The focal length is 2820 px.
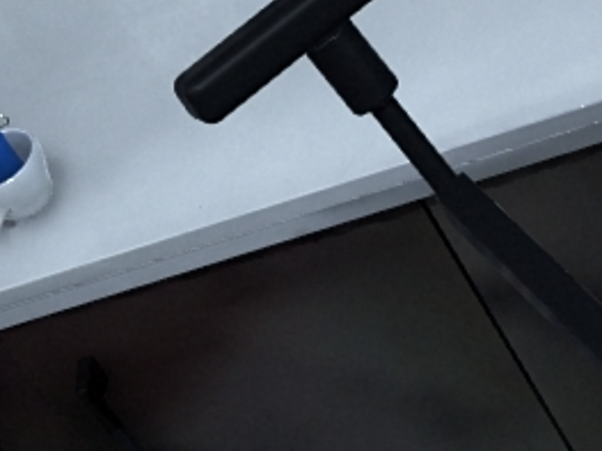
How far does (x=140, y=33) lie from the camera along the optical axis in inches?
86.54

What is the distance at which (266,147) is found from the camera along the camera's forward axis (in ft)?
6.72

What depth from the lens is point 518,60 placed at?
6.543 feet

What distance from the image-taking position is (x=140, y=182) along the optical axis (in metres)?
2.08

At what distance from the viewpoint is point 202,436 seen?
2.20 m

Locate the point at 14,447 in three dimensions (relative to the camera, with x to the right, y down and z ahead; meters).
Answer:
(-0.223, 0.174, 2.216)

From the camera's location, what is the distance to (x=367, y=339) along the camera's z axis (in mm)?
2124

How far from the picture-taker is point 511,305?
6.883ft

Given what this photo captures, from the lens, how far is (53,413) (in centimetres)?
218.6

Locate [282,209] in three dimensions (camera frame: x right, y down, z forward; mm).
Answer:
(-13, -11, 2008)

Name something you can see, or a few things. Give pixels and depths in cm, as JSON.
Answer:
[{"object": "white espresso cup", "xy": [19, 198], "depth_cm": 207.9}]
